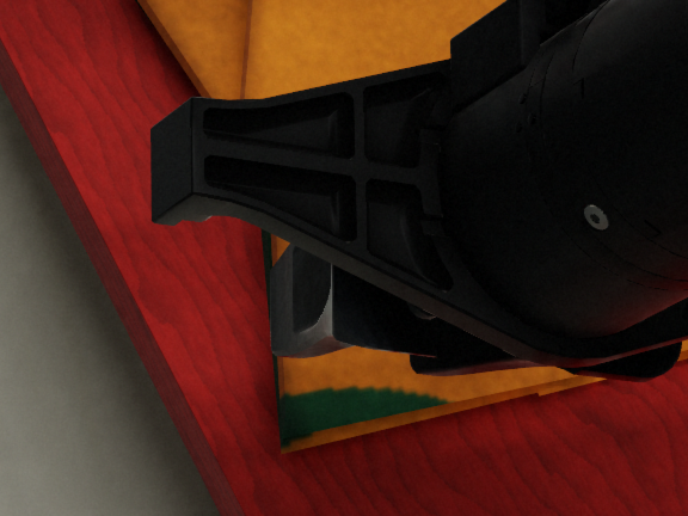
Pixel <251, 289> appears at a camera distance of 0.87 metres.
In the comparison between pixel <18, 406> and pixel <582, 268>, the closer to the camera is pixel <582, 268>.
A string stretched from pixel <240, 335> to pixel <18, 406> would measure 0.10 metres.
